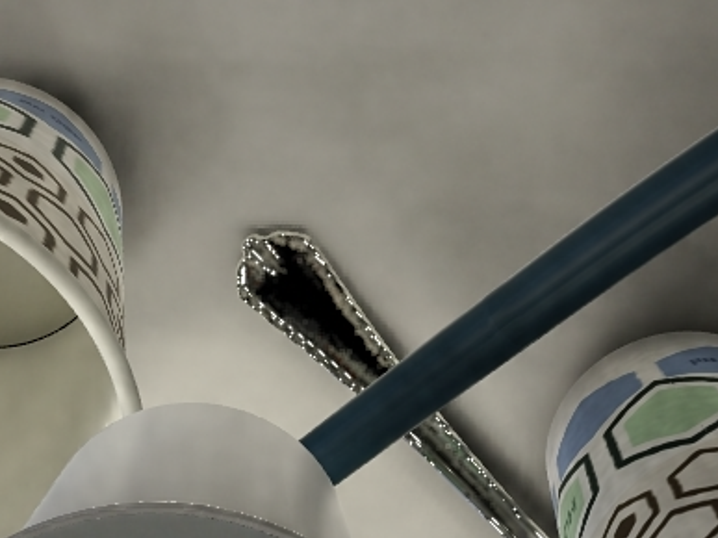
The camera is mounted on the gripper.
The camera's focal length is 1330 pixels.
**Question:** Given the spot at pixel (x=247, y=422) and the spot at pixel (x=585, y=440), return the one closer to the camera.
**Answer:** Looks like the spot at pixel (x=247, y=422).

**Question:** Is the metal spoon at (x=355, y=358) out past 20 centimetres from the camera?
**Answer:** yep

**Question:** Give me the range from the camera to the spot at pixel (x=570, y=128).
**Answer:** Approximately 29.7 centimetres.

**Question:** i need the depth for the spot at pixel (x=633, y=240)
**Answer:** Somewhere near 15.2 centimetres.

**Question:** What is the distance between the camera and the spot at pixel (x=19, y=422)?
**Answer:** It's 26.6 centimetres away.

